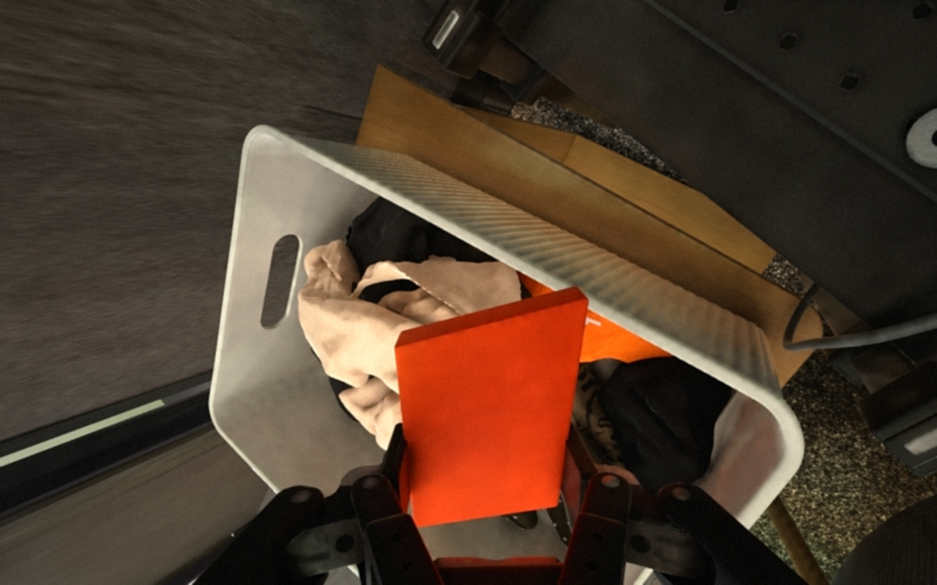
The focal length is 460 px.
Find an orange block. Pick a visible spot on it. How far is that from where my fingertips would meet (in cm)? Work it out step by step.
Where the fingertips would meet: at (484, 439), depth: about 18.4 cm
Orange block: at (508, 460), depth: about 16.4 cm
Ahead = object depth - fingertip depth = 16.4 - 18.4 = -2.0 cm
Right of the fingertips: about 0.8 cm
Down from the fingertips: about 0.1 cm
Straight-line distance = sqrt(ahead^2 + right^2 + down^2) = sqrt((-2.0)^2 + 0.8^2 + 0.1^2) = 2.2 cm
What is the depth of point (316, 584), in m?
0.13
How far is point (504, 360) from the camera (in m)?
0.15
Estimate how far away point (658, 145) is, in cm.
20.5
